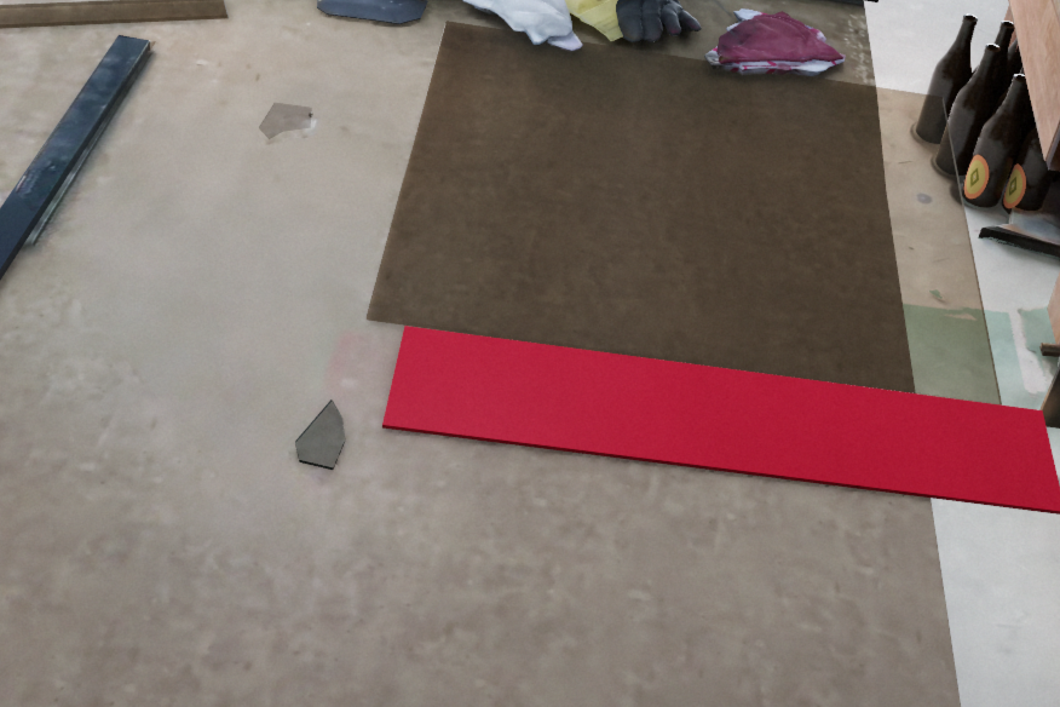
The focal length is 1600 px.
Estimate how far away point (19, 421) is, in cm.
129.2
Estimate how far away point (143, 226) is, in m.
1.50
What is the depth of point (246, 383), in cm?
136.5
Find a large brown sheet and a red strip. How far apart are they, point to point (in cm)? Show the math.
Large brown sheet: pixel (621, 220), depth: about 161.2 cm
Red strip: pixel (819, 431), depth: about 142.4 cm
Difference across the image: about 26.1 cm
Depth difference = 161.2 - 142.4 = 18.8 cm
Distance = sqrt(difference across the image^2 + depth difference^2) = sqrt(26.1^2 + 18.8^2) = 32.2 cm
